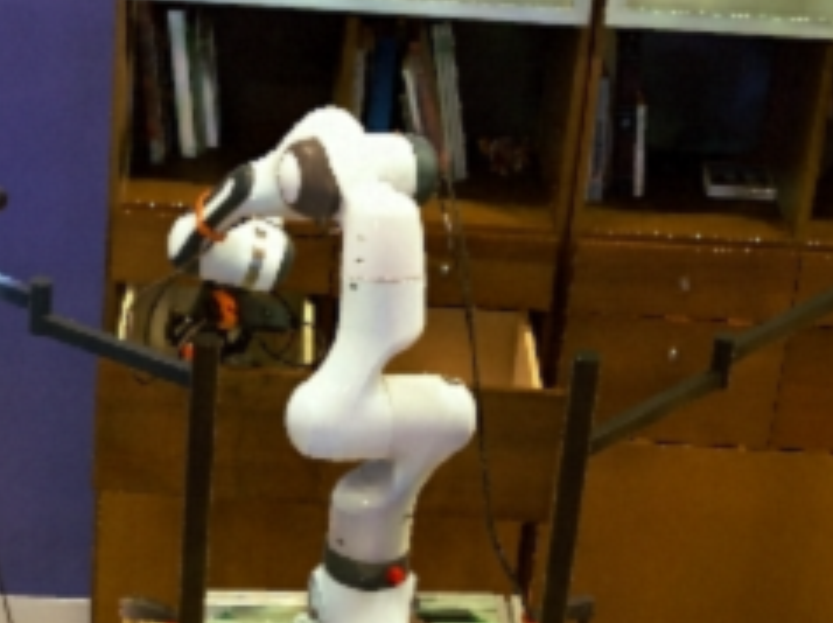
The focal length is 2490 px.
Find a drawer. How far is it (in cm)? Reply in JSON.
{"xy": [733, 299], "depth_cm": 390.5}
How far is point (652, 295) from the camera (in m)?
3.91
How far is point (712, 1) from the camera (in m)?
3.69
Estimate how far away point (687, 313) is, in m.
3.92
